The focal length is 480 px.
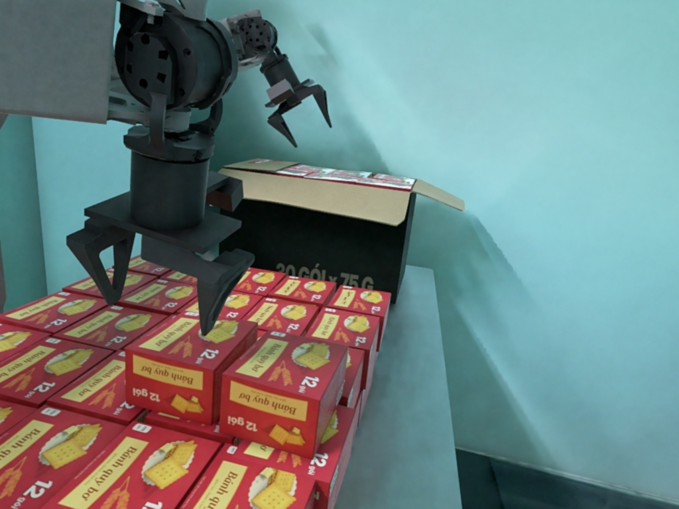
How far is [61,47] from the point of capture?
10.88 inches

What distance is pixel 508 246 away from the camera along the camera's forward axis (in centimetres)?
131.7

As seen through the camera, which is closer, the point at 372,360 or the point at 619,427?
the point at 372,360

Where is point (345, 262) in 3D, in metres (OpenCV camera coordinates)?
(0.013, 0.017, 1.082)

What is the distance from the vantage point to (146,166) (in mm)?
345

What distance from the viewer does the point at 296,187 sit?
100.8 cm

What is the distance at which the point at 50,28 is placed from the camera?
10.59 inches

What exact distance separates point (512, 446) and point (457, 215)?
2.454 ft

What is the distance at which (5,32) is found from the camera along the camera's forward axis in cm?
26.0

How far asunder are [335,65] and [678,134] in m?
0.869

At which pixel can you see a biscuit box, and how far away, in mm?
(260, 388), 419 mm

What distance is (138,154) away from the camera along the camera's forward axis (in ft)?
1.132

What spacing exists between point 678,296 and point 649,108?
0.492m

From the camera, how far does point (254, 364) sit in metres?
0.449

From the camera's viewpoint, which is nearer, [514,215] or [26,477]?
[26,477]

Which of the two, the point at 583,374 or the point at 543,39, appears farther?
the point at 583,374

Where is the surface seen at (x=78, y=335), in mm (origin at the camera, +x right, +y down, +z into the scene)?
(-323, 100, 592)

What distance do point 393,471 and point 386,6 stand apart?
3.639ft
